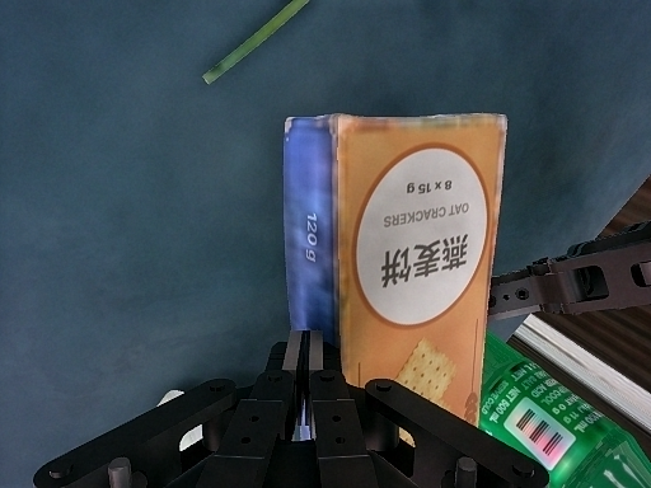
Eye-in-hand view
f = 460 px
Tell me how far it is between the spot at (295, 356) and the spot at (337, 144).
Options: 28.4 cm | 7.9 cm | 15.0 cm | 53.9 cm
7.9 cm
Along the viewing direction, how far away is the spot at (309, 478)?
Options: 2.9 cm | 11.1 cm | 5.6 cm
11.1 cm
How far is the spot at (351, 280) from where the picture was taken?
Options: 5.7 cm | 18.2 cm | 10.2 cm
18.2 cm
How far is the spot at (532, 406) located from the spot at (351, 280)?
Options: 8.0 cm | 37.6 cm | 17.3 cm
17.3 cm
Say the depth of the spot at (295, 356).
Options: 11.1 cm | 17.2 cm
17.2 cm
Determine whether the spot at (357, 390) or the spot at (532, 406) is closer to the camera.
Options: the spot at (357, 390) | the spot at (532, 406)
the spot at (357, 390)
From the camera, how far is the spot at (337, 144)?
Options: 16.5 cm | 11.1 cm | 7.4 cm
16.5 cm
